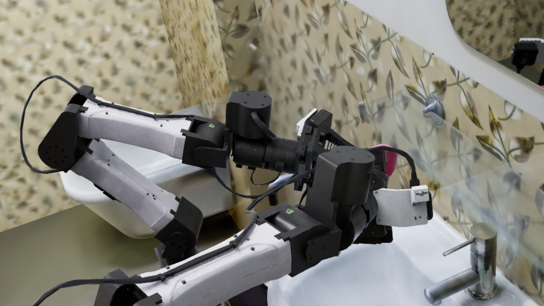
- What distance is the chrome basin tap @ (x=485, y=248) from the camera at in centimeters?
= 118.7
- Can you tell how far the clear glass shelf @ (x=472, y=173) is from the camera in centimeters?
= 115.5
- Depth reading at point (x=362, y=167) in centimeters?
= 89.1
- Can you tell if point (x=456, y=20) is more than 50cm away from the camera? Reply YES or NO.
= YES
